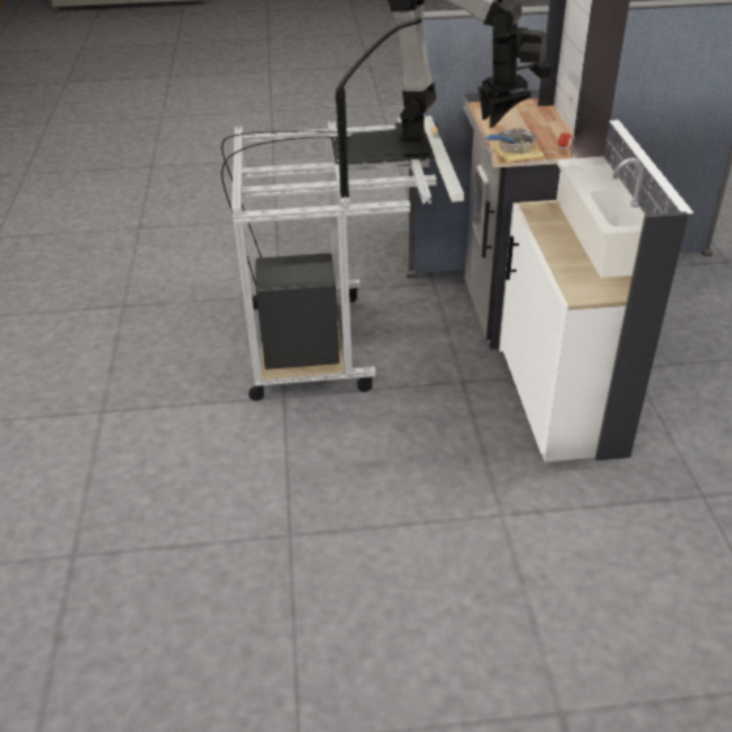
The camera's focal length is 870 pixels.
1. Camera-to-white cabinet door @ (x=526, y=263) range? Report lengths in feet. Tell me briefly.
7.1 ft or so.
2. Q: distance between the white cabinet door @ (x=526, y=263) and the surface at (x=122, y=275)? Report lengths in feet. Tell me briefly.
My estimate is 4.7 ft.
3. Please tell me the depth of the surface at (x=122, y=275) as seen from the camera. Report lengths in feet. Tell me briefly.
Around 9.6 ft.
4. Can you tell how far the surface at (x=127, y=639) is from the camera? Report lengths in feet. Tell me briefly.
About 6.0 ft from the camera.
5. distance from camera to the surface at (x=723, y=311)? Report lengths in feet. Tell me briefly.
It's 8.8 ft away.
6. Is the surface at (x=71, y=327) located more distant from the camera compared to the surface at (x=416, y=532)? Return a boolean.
True
